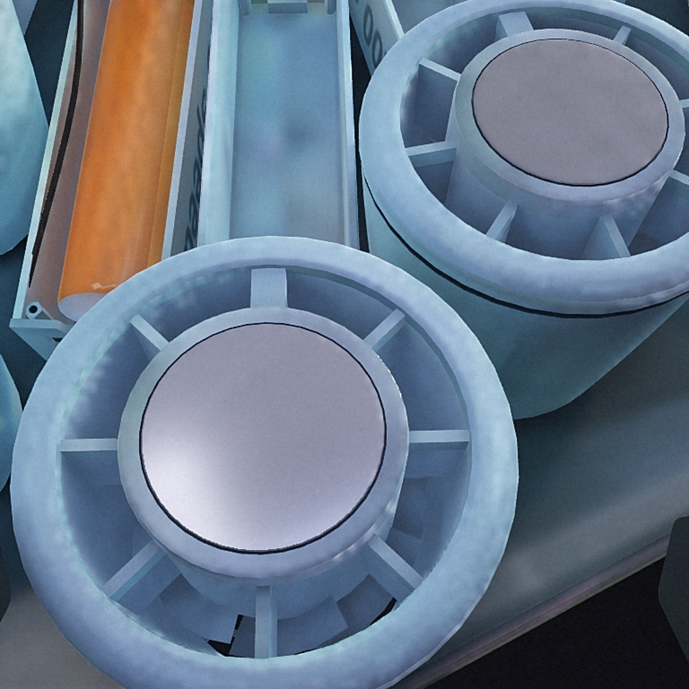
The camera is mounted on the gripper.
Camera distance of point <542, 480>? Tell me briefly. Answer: About 15.1 centimeters.
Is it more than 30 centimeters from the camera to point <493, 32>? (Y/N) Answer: N.
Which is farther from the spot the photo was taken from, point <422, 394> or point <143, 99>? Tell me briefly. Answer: Looks like point <143, 99>.
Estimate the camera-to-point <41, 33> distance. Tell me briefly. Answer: Somewhere near 20.4 centimeters.
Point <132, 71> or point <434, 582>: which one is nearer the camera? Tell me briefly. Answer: That would be point <434, 582>.
